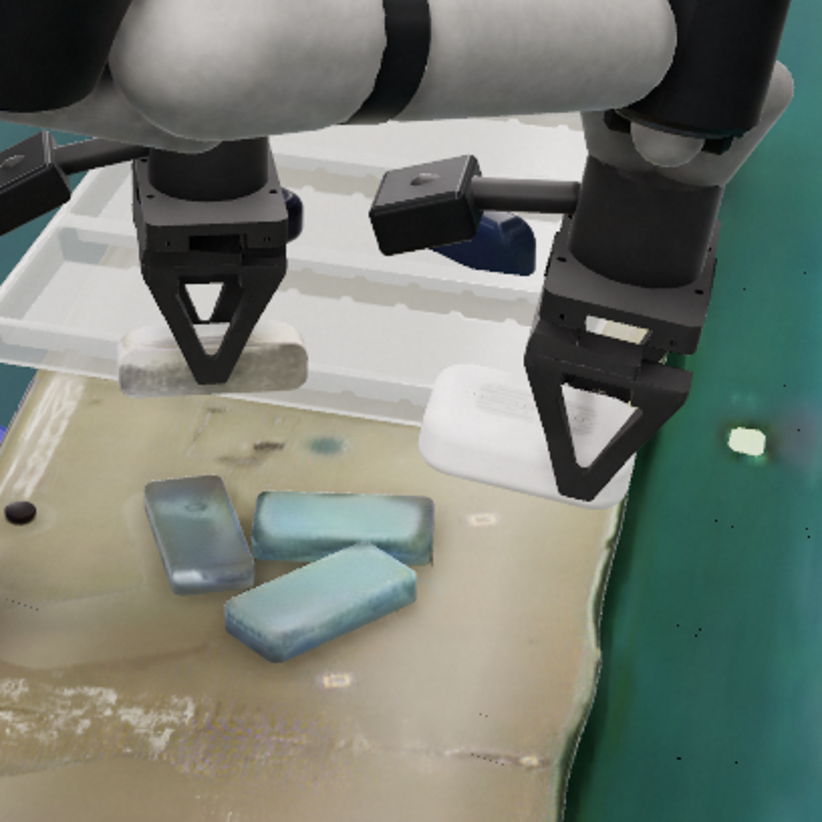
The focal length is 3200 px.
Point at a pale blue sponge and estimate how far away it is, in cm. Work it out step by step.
Pixel: (377, 577)
Opposite edges: (237, 638), (404, 564)
Apparent size = √((404 - 237)² + (638 - 564)²) = 183 px
True size ≈ 8.8 cm
Distance from the camera = focal length × true size / apparent size = 3200 × 8.8 / 183 = 153.9 cm
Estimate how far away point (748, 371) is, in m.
1.714
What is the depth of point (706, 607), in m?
1.508
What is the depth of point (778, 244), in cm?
185.0
